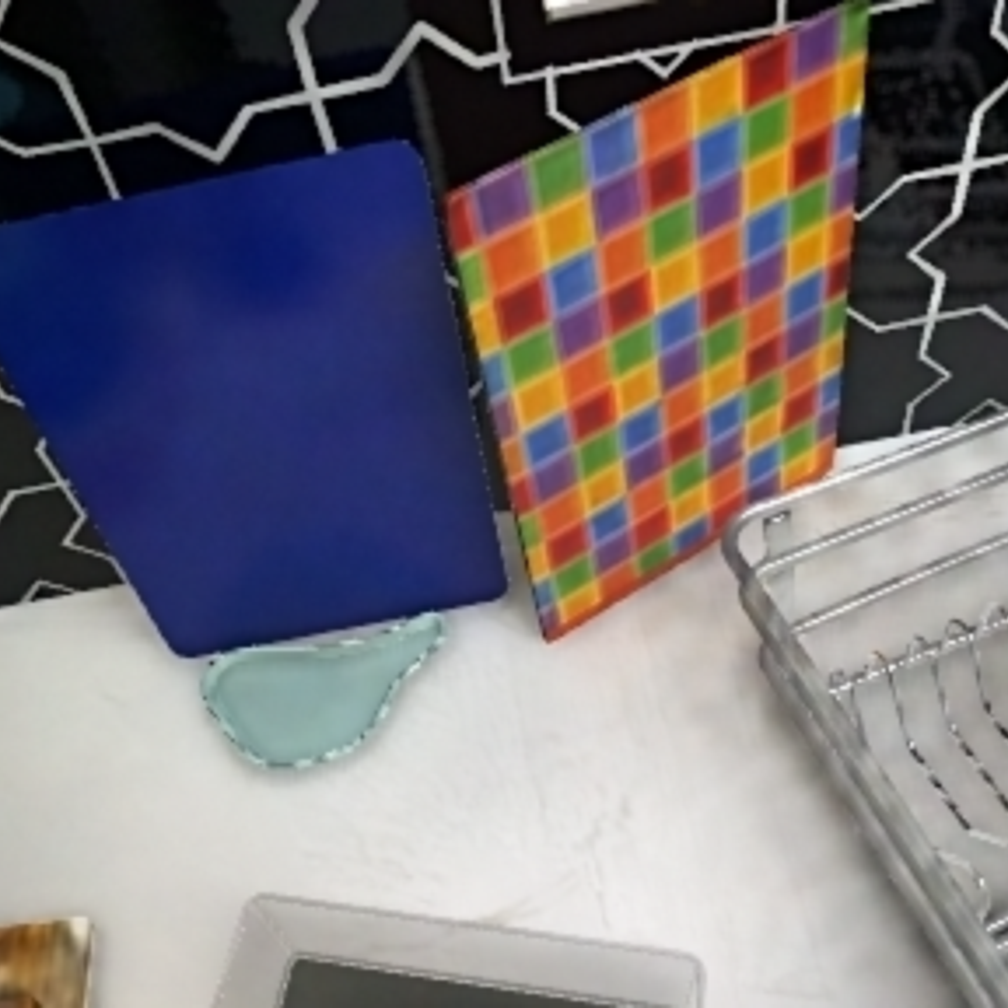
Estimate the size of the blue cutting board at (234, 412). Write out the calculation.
Real size: about 22.4 cm
Endpoints: (49, 451), (465, 365)
Apparent size = sqrt((465 - 49)^2 + (451 - 365)^2) = 425 px
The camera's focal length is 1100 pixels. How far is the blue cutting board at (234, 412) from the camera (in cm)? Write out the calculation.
Distance from the camera = focal length * real size / apparent size = 1100 * 22.4 / 425 = 58.0 cm
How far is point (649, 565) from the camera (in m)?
0.689
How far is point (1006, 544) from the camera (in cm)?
65.0
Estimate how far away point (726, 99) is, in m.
0.498
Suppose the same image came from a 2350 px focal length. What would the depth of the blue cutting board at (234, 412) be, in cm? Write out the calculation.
Distance from the camera = focal length * real size / apparent size = 2350 * 22.4 / 425 = 123.9 cm
